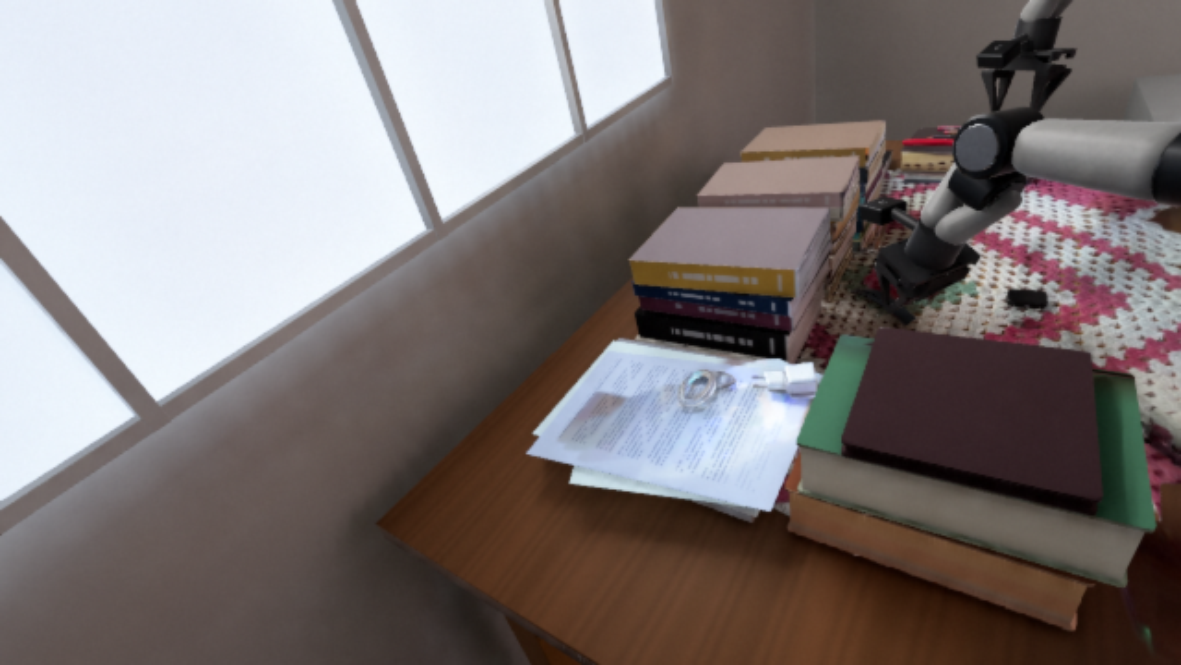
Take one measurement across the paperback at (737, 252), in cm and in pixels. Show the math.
Real size ≈ 24.3 cm
Edges: (637, 252), (821, 252)
Size in the image = 821 - 637 = 184 px
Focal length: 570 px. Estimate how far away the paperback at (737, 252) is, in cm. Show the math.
Distance from the camera = focal length · real size / size in the image = 570 · 24.3 / 184 = 75.3 cm
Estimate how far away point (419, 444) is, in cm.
84.9
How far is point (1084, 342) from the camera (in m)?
0.692
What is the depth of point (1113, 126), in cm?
48.0
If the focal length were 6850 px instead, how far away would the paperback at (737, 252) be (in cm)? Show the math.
Distance from the camera = focal length · real size / size in the image = 6850 · 24.3 / 184 = 904.6 cm
